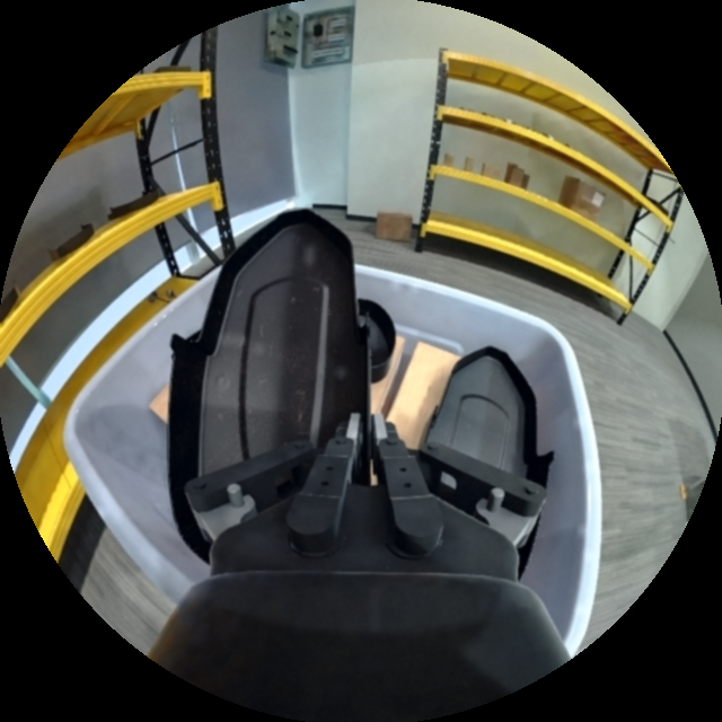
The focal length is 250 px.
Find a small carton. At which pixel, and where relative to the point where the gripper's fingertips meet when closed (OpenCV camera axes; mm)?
(398,223), offset (278, -1064, 1522)

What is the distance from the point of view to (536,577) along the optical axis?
0.133m

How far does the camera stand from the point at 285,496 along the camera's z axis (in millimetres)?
94

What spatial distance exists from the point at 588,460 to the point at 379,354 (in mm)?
280

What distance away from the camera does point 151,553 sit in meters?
0.097

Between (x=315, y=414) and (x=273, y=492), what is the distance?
0.089 m

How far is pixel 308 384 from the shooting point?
0.183 m

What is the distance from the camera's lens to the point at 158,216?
1.455ft

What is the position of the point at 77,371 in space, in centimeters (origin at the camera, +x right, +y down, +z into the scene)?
(-113.2, 4.3, 53.7)

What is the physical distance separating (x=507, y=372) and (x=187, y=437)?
384 mm

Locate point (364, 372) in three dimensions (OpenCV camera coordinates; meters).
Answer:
(0.003, 0.008, 0.175)

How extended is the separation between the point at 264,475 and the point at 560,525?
26.0cm

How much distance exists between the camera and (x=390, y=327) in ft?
1.054

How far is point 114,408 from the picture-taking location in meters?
0.216

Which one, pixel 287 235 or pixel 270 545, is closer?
pixel 270 545

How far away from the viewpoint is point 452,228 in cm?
147.0

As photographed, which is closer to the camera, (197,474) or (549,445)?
(197,474)

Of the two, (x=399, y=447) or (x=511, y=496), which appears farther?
(x=399, y=447)
